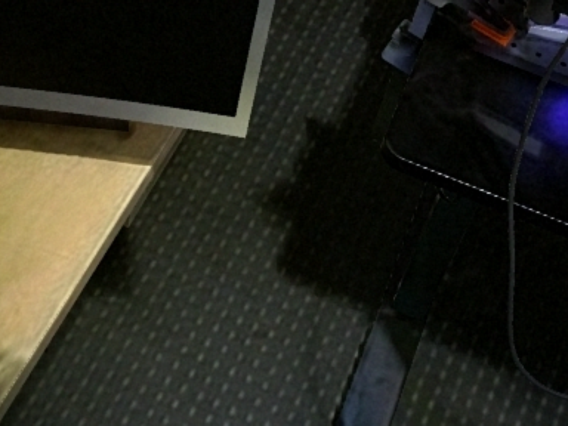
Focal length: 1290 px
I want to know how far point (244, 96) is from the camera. Roughly 92 cm.
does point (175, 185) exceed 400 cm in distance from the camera No.
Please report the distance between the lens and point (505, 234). Roughly 204 cm.
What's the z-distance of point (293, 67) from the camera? Roughly 217 cm.
